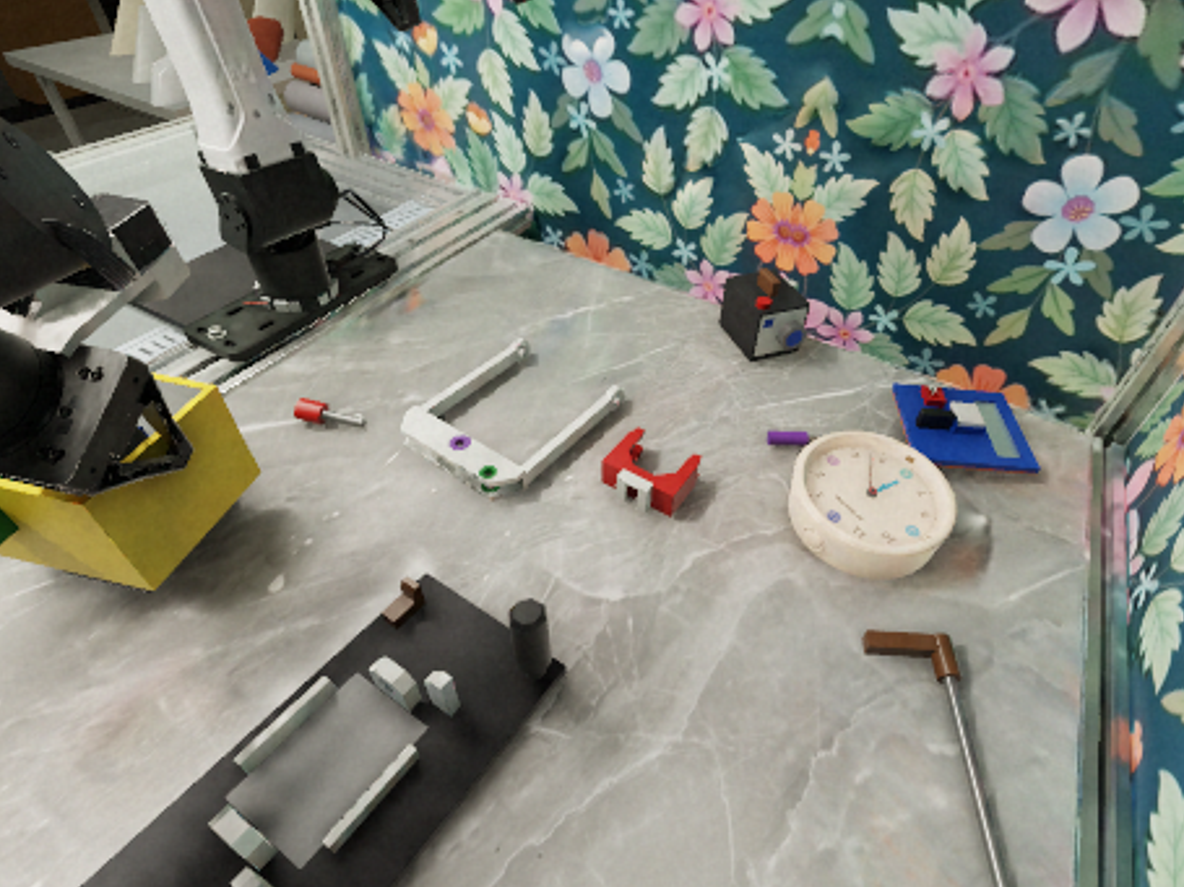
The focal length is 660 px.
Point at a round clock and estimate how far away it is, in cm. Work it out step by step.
Position in the image: (836, 485)
Edge pixels: (793, 468), (941, 542)
Apparent span = sqrt((941 - 793)^2 + (542 - 468)^2) = 165 px
Actual span: about 11.9 cm
Distance = focal length * actual span / apparent span = 660 * 11.9 / 165 = 47.6 cm
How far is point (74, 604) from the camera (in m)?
0.425
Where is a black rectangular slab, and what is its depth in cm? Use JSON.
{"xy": [225, 870], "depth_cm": 32.5}
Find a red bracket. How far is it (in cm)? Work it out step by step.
Position in the image: (615, 464)
Edge pixels: (609, 454), (689, 491)
Apparent span = sqrt((689 - 609)^2 + (491 - 454)^2) = 88 px
Actual span: about 7.1 cm
Distance = focal length * actual span / apparent span = 660 * 7.1 / 88 = 53.2 cm
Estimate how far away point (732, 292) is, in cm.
67.0
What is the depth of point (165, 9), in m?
0.469
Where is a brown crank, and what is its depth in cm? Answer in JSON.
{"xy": [948, 675], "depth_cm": 42.8}
